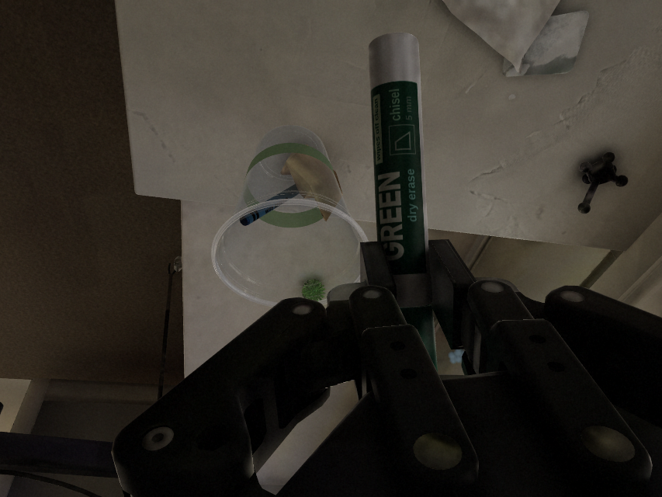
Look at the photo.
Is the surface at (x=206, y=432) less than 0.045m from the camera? no
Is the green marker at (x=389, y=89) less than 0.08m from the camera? no
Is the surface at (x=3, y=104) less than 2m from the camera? yes
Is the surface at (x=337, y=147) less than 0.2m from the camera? no
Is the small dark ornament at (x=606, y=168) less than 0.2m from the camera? no
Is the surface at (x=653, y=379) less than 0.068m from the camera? no
